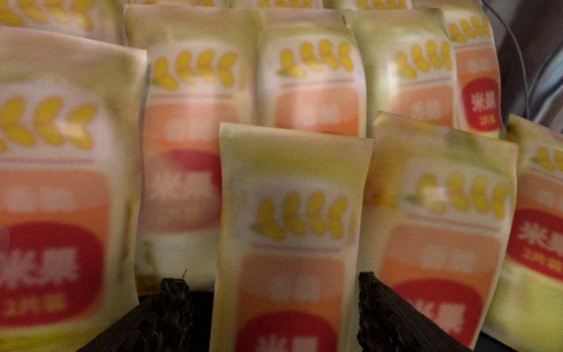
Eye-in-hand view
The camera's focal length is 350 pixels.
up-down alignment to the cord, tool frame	up 6.8 centimetres
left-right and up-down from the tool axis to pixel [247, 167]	left 0.6 centimetres; up 3.5 centimetres
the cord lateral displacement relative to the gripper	right 12.4 centimetres
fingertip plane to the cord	14.0 centimetres
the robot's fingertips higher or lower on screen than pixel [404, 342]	higher
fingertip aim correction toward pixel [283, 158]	right 0.3 centimetres; up 3.6 centimetres
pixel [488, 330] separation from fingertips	8.2 centimetres
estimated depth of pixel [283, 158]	9.3 centimetres
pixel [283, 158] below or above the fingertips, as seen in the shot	above
